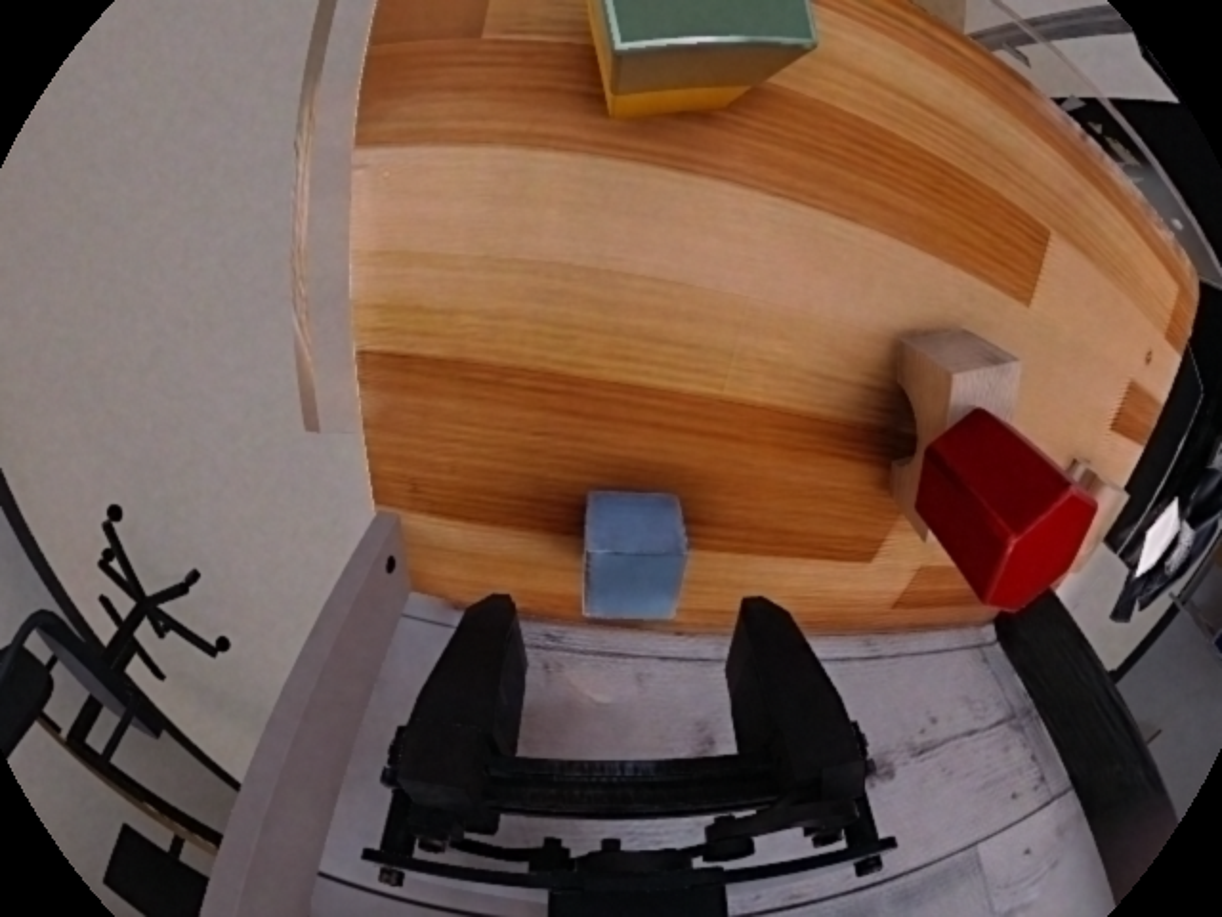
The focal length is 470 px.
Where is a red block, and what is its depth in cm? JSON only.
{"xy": [1028, 522], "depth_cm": 7.2}
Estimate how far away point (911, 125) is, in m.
0.088
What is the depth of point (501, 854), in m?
0.071
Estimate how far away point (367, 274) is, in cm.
11.3
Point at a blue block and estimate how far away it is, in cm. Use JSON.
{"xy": [657, 551], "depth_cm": 12.8}
